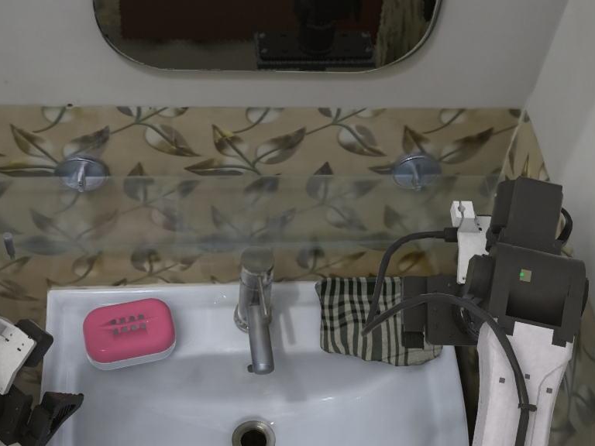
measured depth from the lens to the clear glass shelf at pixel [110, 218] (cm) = 105.3
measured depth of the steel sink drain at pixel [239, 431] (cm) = 129.7
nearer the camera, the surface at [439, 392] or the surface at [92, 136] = surface at [92, 136]
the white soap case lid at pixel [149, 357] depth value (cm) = 119.7
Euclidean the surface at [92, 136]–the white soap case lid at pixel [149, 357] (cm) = 31.9
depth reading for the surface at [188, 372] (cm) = 125.6
